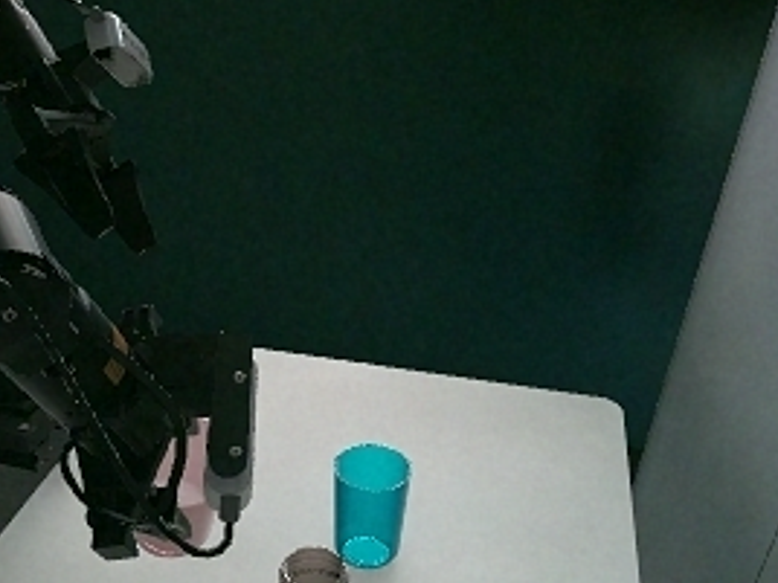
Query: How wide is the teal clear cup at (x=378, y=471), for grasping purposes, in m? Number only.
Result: 0.065
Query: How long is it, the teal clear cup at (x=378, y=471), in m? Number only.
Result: 0.113
